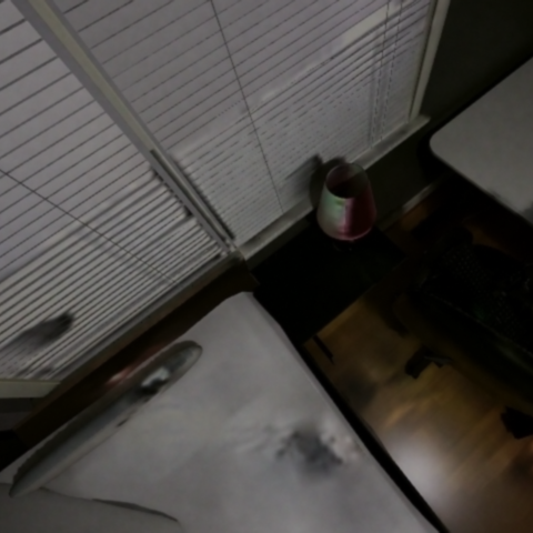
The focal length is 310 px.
Side to side, the width of the bedside lamp is about 18.2 cm.
Seen from the camera, the bedside lamp lies at a depth of 92.9 cm.
